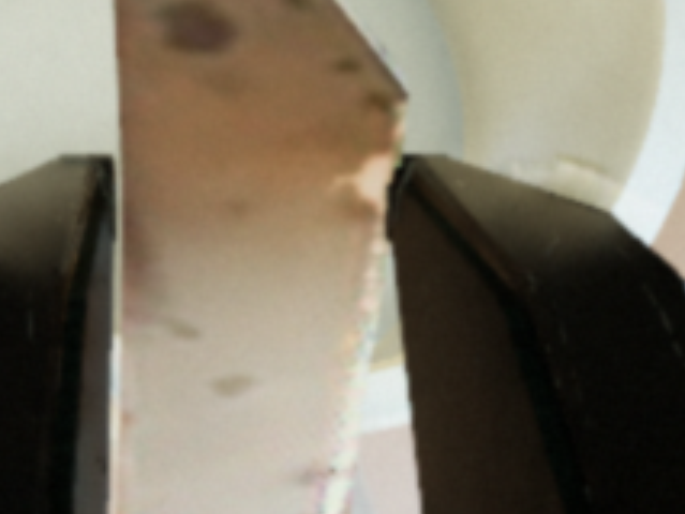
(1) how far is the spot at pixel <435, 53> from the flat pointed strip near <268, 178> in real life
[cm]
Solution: approx 15.4 centimeters
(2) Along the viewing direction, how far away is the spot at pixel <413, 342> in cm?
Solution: The camera is 9.4 centimeters from the spot at pixel <413, 342>.
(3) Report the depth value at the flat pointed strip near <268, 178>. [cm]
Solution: It's about 9.9 centimeters away.
